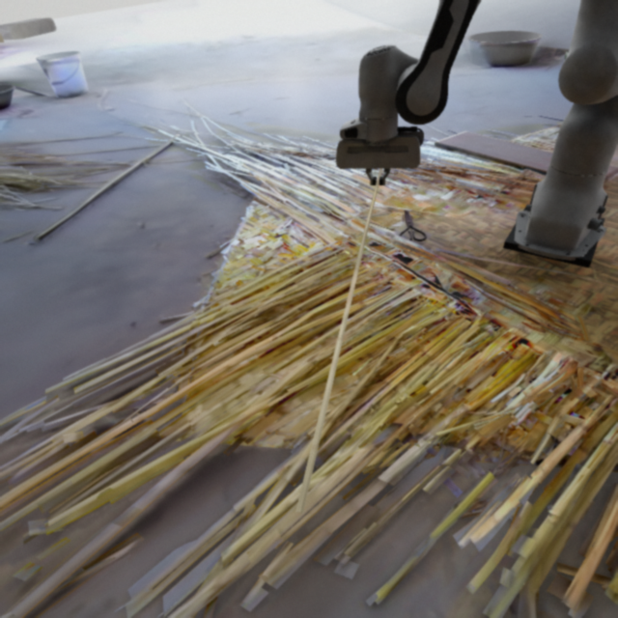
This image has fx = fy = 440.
Seen from the camera, the bamboo pole at x=124, y=176 lies at a depth of 159.4 centimeters.
Seen from the camera, the wooden board at x=484, y=149 lies at a depth of 149.6 centimeters.
Seen from the camera, the surface at x=589, y=205 lies at a depth of 90.2 centimeters.
Seen from the camera, the reed strips at x=453, y=262 lies at a depth of 99.9 centimeters.
